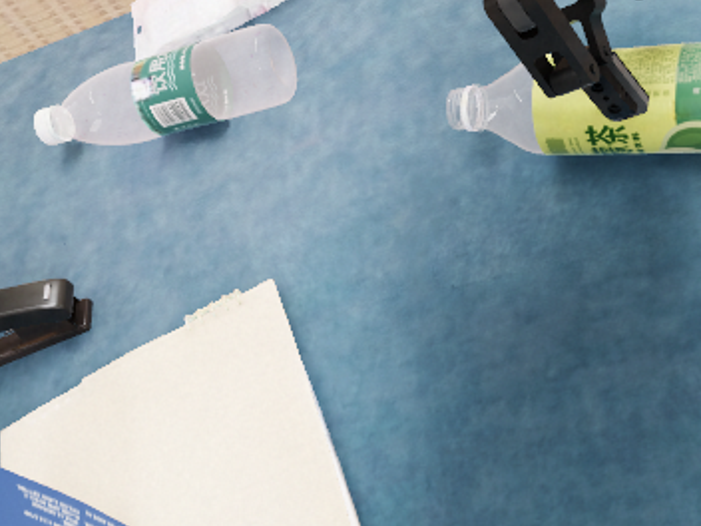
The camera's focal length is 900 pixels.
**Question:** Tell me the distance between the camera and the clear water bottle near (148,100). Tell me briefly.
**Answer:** 69.4 centimetres, roughly.

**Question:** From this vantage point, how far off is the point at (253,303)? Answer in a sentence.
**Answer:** It's roughly 59.0 centimetres from the lens.

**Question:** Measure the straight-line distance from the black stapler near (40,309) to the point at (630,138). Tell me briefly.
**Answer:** About 40.5 centimetres apart.

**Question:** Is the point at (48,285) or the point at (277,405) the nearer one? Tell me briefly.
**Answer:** Closer: the point at (277,405)

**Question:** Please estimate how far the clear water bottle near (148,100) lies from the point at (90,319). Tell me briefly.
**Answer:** Roughly 17.3 centimetres.

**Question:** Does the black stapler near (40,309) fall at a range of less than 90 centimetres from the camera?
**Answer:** Yes.

